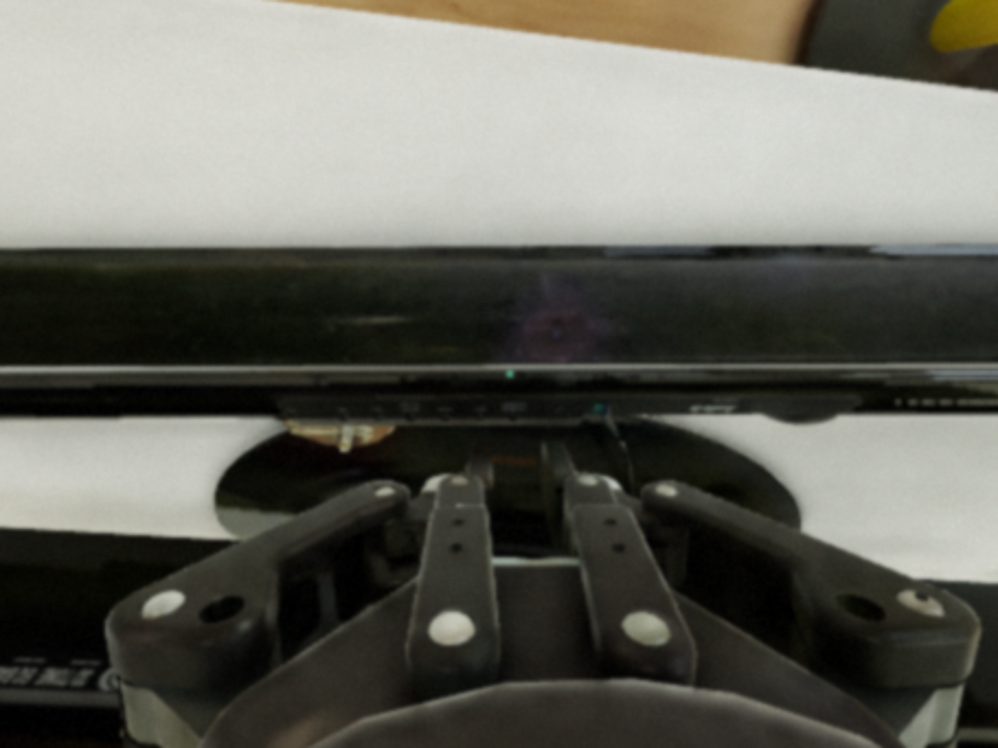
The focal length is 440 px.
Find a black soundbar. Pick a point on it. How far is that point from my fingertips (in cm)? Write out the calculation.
Where the fingertips would meet: at (517, 467), depth: about 15.9 cm
Black soundbar: at (562, 306), depth: about 16.5 cm
Ahead = object depth - fingertip depth = 16.5 - 15.9 = 0.6 cm
Right of the fingertips: about 1.7 cm
Down from the fingertips: about -5.9 cm
Straight-line distance = sqrt(ahead^2 + right^2 + down^2) = sqrt(0.6^2 + 1.7^2 + (-5.9)^2) = 6.2 cm
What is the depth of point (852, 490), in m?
0.297
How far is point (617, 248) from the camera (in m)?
0.182
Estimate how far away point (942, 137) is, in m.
0.190
